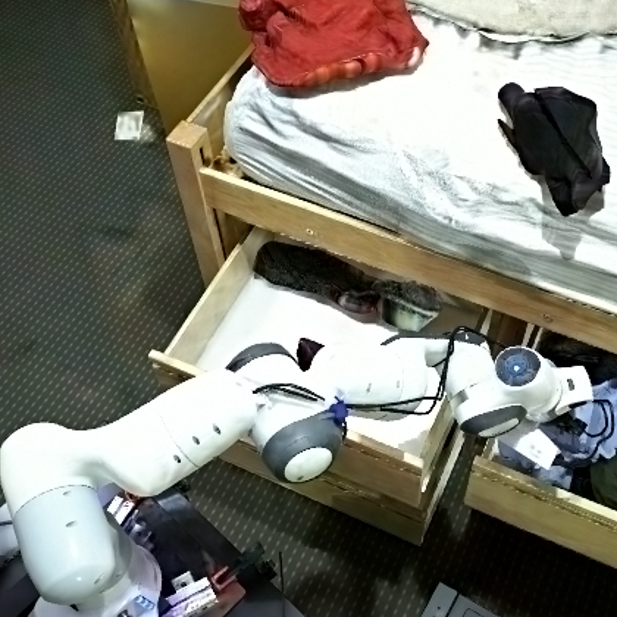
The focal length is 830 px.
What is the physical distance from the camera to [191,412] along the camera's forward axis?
3.503ft

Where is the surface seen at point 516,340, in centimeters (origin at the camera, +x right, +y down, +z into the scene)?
(45.0, 6.8, 178.7)

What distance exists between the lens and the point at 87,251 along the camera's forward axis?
2.883 meters

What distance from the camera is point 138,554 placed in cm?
130.8

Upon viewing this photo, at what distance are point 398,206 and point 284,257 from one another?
0.504m

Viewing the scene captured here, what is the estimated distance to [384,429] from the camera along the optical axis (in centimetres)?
181.0

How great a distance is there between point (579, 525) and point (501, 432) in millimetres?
322

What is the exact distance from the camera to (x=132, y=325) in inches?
106.05

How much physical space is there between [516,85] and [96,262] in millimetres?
1811

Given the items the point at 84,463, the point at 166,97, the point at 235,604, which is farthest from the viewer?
the point at 166,97

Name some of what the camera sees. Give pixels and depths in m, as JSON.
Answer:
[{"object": "black cloth", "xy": [551, 150], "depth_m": 1.313}, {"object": "dark clothes", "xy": [278, 268], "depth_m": 1.983}]

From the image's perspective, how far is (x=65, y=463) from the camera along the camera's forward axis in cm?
109.4

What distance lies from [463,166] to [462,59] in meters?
0.249

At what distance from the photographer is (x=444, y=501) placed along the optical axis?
2.284 metres

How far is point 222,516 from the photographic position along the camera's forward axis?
230.4cm

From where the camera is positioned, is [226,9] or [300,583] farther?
[226,9]

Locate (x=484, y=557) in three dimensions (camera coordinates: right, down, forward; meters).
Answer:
(0.464, 0.658, 2.189)

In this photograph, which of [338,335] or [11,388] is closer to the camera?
[338,335]
